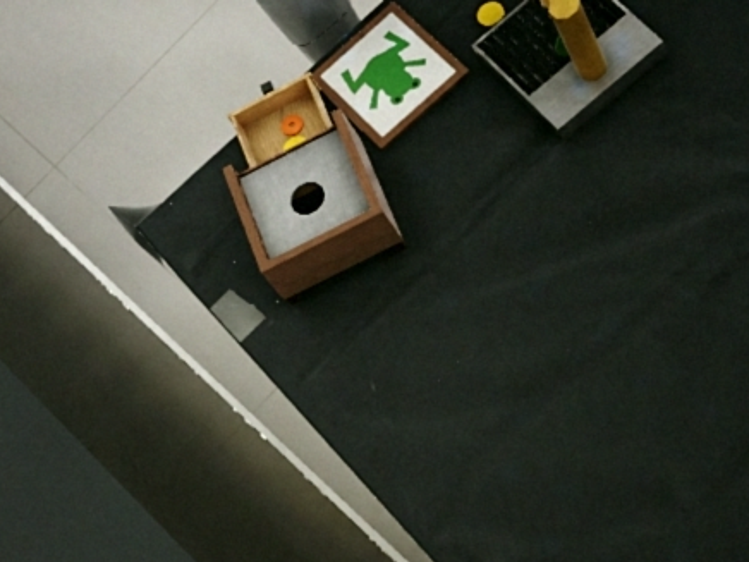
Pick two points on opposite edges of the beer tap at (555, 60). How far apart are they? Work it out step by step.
Actual span ~ 14.9 cm
Opposite edges: (516, 94), (621, 5)
Span in pixels = sqrt((621 - 516)**2 + (94 - 5)**2) = 138 px
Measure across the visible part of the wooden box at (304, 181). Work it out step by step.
Actual span ~ 15.1 cm
Opposite edges: (237, 210), (367, 155)
Span in pixels = sqrt((367 - 237)**2 + (210 - 155)**2) = 141 px
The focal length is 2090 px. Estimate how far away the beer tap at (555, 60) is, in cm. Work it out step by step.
Distance from the camera = focal length * actual span / span in pixels = 2090 * 14.9 / 138 = 225.7 cm
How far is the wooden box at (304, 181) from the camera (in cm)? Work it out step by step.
Distance from the camera = focal length * actual span / span in pixels = 2090 * 15.1 / 141 = 223.8 cm
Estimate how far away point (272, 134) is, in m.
2.343
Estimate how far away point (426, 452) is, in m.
2.135
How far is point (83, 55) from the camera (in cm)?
352.4
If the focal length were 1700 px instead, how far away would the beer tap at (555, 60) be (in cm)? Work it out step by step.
Distance from the camera = focal length * actual span / span in pixels = 1700 * 14.9 / 138 = 183.6 cm
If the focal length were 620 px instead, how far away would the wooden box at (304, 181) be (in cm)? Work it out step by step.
Distance from the camera = focal length * actual span / span in pixels = 620 * 15.1 / 141 = 66.4 cm
